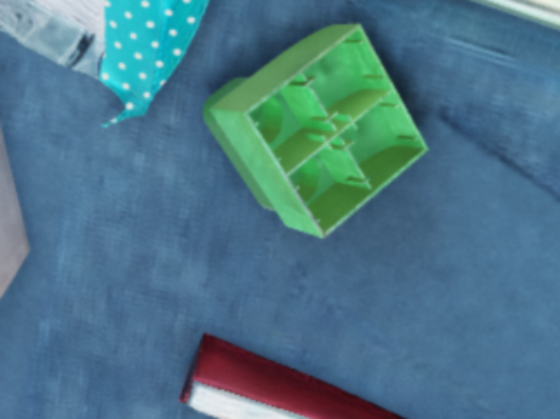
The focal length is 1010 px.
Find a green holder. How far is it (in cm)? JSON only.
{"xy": [300, 133], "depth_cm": 43.4}
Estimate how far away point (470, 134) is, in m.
0.452
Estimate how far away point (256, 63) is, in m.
0.439
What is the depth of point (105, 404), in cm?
55.8
